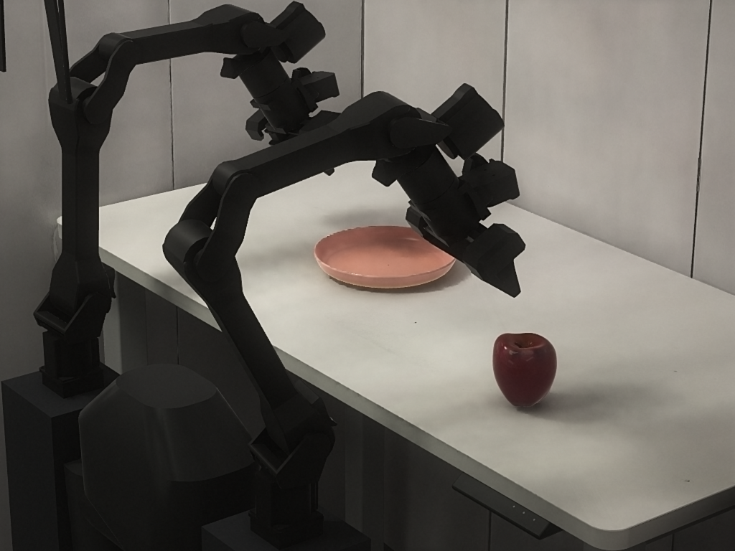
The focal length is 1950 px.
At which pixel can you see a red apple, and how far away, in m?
(532, 362), 2.252 m

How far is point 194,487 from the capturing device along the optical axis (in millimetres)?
2301

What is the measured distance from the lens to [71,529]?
2591 millimetres

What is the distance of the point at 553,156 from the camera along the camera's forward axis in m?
2.873

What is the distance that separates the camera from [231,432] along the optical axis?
7.709 feet

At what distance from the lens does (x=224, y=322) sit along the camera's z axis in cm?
209.1

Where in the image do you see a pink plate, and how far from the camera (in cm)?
[357,250], 277.5 cm

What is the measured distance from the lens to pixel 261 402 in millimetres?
2185

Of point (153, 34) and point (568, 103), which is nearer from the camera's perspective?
point (153, 34)

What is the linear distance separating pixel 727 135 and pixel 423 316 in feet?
1.542

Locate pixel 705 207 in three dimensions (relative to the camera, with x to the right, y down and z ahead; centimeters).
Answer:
(45.8, -9.2, 264.5)

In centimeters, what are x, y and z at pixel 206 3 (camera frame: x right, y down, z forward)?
(-24.9, -41.9, 301.1)

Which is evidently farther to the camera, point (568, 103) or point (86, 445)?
point (568, 103)

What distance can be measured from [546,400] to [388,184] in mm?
369

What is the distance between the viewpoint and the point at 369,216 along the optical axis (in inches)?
115.00

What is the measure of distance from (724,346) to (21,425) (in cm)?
93.0

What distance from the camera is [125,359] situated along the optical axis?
116.18 inches

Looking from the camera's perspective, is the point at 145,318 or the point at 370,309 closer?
the point at 370,309

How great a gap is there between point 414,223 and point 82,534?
2.179 feet
